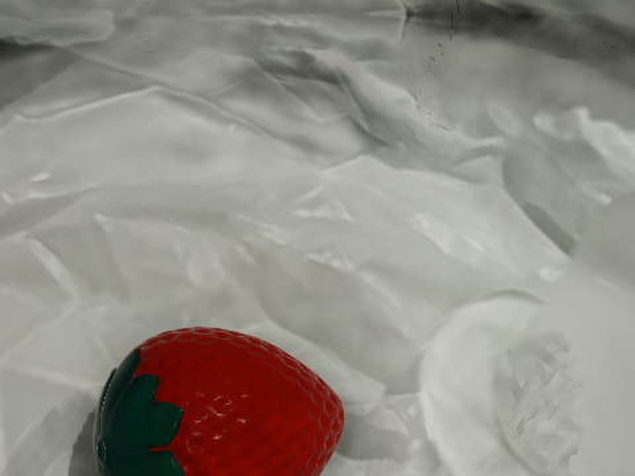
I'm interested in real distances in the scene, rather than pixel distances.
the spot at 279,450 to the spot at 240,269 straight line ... 0.054 m
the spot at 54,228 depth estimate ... 0.557 m
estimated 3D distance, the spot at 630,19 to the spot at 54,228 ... 0.130 m
